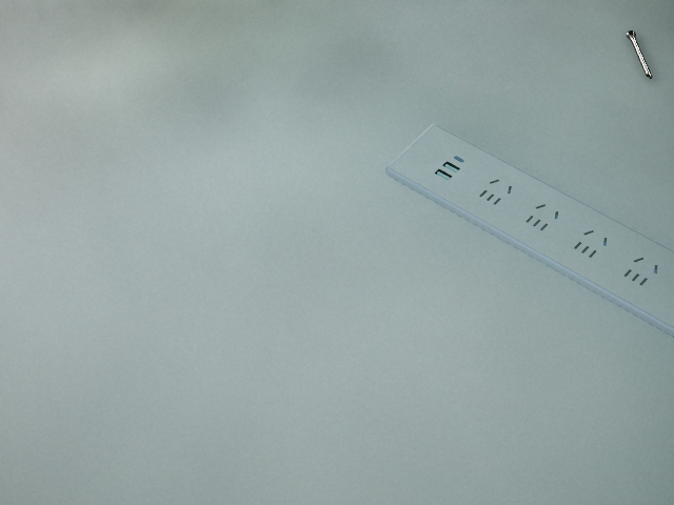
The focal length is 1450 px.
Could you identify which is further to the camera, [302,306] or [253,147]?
[253,147]

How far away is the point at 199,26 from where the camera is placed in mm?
1199

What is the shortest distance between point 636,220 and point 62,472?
0.430m

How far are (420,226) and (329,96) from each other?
6.11 inches

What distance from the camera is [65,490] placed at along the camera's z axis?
0.927m

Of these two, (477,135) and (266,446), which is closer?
(266,446)

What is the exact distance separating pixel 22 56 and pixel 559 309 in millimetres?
510

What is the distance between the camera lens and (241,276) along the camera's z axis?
1.024 m

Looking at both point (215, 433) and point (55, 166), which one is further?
point (55, 166)

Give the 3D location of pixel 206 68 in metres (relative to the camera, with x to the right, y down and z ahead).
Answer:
(-0.105, -0.148, 1.165)

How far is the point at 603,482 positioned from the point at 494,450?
2.78 inches

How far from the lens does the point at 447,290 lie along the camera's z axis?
3.267ft

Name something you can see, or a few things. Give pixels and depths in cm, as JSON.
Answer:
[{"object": "long white strip", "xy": [482, 185], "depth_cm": 104.7}]

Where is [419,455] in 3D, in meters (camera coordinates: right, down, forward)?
(0.052, 0.128, 0.915)

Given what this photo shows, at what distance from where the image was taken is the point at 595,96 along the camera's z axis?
1.098m

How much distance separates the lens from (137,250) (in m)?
1.050

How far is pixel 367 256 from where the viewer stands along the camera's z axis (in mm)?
1023

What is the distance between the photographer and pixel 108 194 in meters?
1.089
